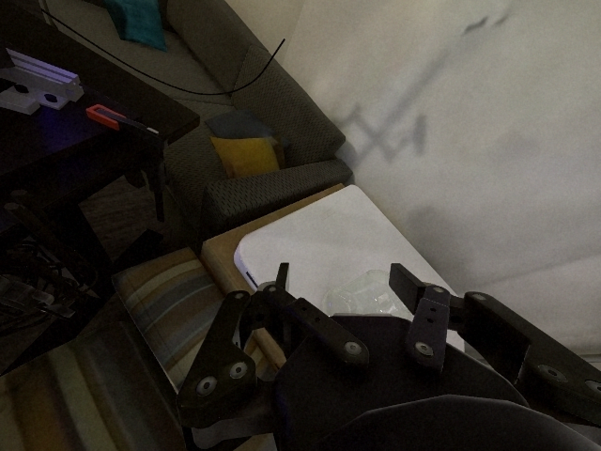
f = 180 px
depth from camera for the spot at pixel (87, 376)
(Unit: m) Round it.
Approx. 0.33 m
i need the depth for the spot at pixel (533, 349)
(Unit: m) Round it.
Approx. 0.07 m
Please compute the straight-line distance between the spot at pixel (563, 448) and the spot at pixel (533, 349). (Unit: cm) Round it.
Approx. 7 cm
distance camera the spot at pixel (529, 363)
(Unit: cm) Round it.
Approx. 6 cm
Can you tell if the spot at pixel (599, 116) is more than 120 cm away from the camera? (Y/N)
N
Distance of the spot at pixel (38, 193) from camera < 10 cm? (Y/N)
N
